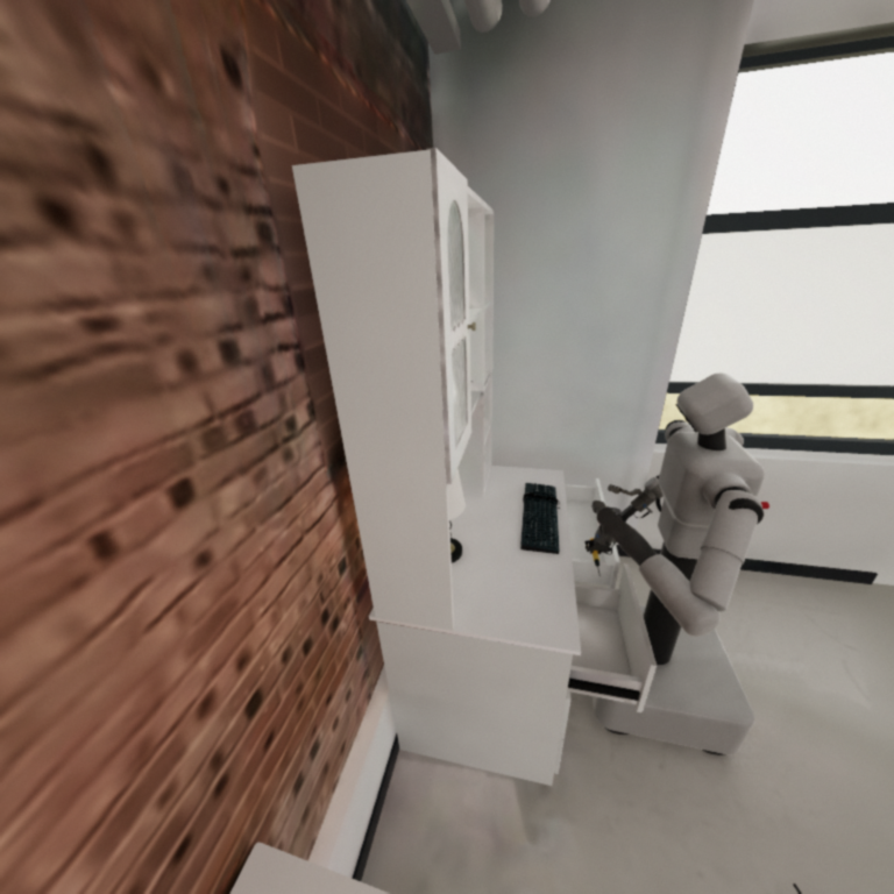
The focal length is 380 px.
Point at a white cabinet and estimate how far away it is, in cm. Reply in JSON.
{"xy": [456, 325], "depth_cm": 87.7}
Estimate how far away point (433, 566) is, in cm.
102.3
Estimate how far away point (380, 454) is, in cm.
90.0
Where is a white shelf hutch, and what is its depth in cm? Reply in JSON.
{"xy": [363, 262], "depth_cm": 71.4}
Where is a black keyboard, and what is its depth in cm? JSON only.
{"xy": [539, 537], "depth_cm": 143.5}
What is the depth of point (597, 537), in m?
1.233
